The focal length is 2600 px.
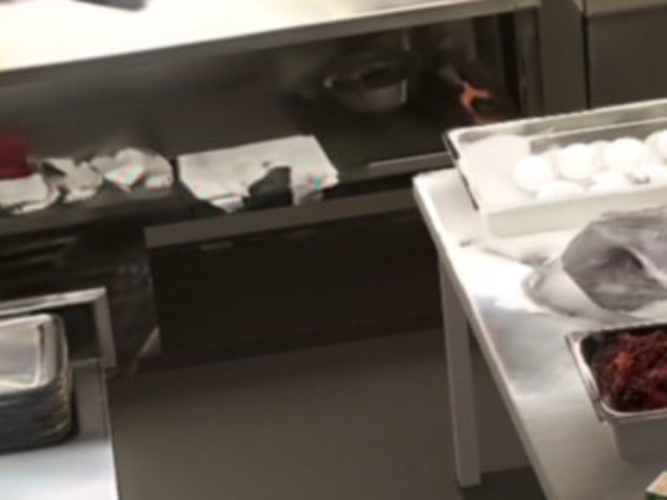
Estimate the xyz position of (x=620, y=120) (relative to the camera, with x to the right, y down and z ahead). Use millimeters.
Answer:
(505, -228, 4593)

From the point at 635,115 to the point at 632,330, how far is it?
892 millimetres

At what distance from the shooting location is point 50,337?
13.090 feet

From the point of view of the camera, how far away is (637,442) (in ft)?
11.787

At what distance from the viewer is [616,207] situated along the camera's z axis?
14.129ft

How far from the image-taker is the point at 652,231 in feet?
13.024

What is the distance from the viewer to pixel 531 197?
4449mm

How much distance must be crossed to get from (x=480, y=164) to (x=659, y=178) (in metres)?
0.362

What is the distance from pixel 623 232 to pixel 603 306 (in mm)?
121

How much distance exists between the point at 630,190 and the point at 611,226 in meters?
0.251

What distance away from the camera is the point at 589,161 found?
4.466 meters

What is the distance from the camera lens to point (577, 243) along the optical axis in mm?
4068

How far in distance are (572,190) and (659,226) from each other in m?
0.391

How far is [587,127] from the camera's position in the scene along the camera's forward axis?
15.060ft

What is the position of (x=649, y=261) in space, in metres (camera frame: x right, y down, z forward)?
(0.479, 0.018, 3.957)

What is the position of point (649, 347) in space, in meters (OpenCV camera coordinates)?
(0.447, 0.138, 3.697)

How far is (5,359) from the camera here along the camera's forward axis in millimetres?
3937
